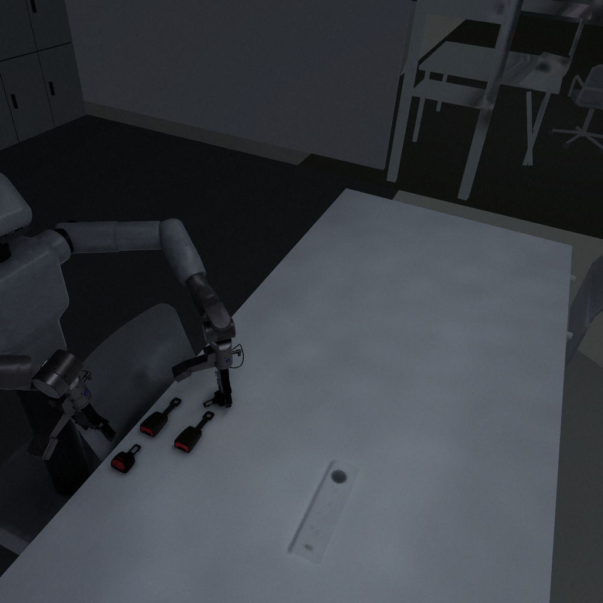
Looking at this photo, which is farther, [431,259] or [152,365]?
[431,259]

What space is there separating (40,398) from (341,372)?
93.9 centimetres

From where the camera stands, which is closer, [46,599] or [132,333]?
[46,599]

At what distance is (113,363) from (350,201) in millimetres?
1609

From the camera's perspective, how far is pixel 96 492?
1.409m

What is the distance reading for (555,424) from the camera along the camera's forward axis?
1679 mm

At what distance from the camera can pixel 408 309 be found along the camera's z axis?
2.096 m

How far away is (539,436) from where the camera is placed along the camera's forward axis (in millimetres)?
1641

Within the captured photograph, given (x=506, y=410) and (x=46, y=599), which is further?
(x=506, y=410)

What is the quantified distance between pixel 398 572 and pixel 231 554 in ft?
1.329

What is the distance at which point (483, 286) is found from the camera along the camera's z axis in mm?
2248

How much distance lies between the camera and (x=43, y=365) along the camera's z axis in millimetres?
1108

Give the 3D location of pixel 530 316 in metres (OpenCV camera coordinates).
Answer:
(0.899, 0.059, 2.105)

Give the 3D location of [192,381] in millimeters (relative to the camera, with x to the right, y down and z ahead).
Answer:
(-353, 258, 1736)

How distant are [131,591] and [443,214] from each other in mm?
2173

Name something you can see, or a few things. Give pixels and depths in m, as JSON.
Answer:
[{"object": "black seat belt buckle", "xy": [152, 424], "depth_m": 1.550}]

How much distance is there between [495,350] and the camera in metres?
1.939

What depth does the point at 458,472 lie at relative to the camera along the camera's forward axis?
152.1 centimetres
